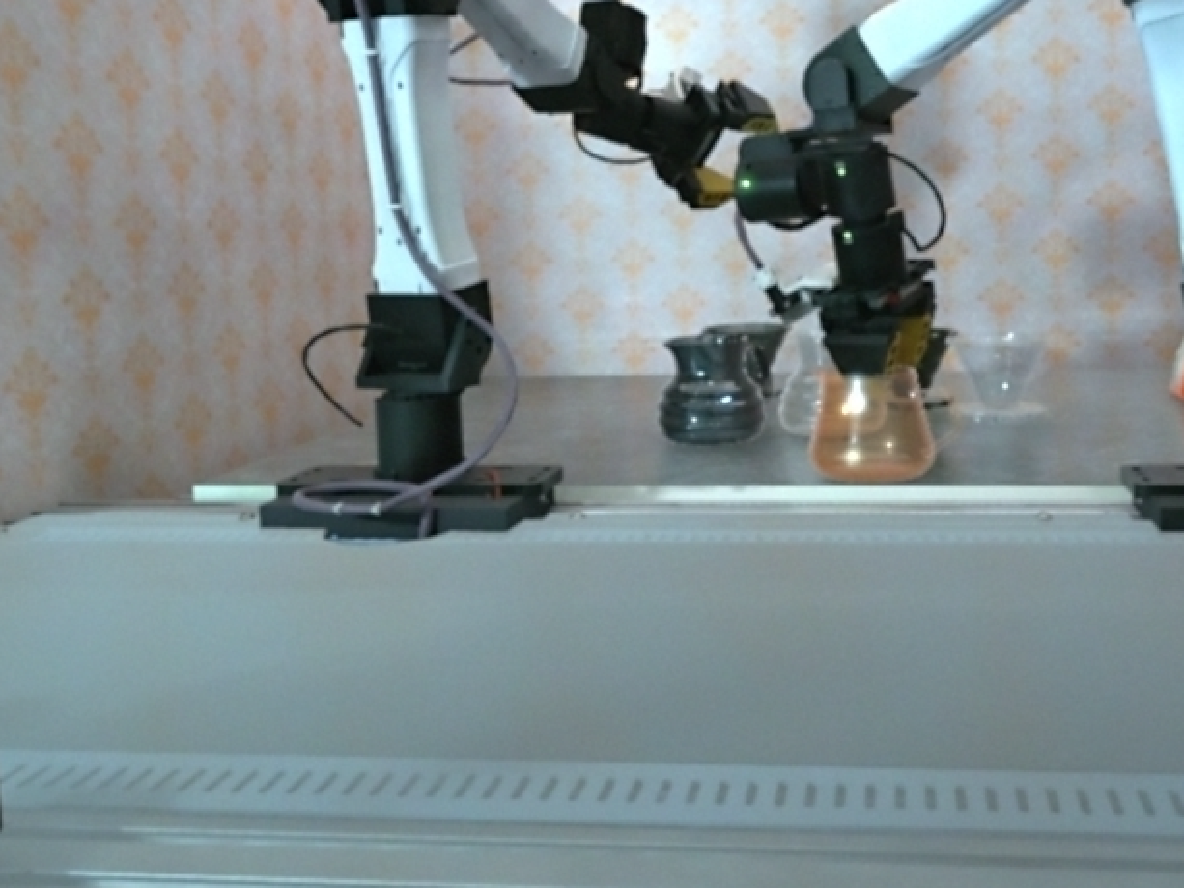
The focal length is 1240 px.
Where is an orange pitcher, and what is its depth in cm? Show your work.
Position in the image: (883, 419)
Endpoints: (815, 423), (963, 423)
Span in the image = 963 − 815 = 148 px
Physical span ≈ 11.7 cm
Depth = focal length × physical span / span in the image = 1240 × 11.7 / 148 = 98.0 cm
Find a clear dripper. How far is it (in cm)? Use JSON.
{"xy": [987, 373], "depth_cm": 121.6}
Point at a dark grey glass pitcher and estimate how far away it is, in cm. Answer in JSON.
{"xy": [713, 377], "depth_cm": 114.6}
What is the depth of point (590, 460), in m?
1.096
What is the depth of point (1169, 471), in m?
0.865
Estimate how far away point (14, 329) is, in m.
0.940
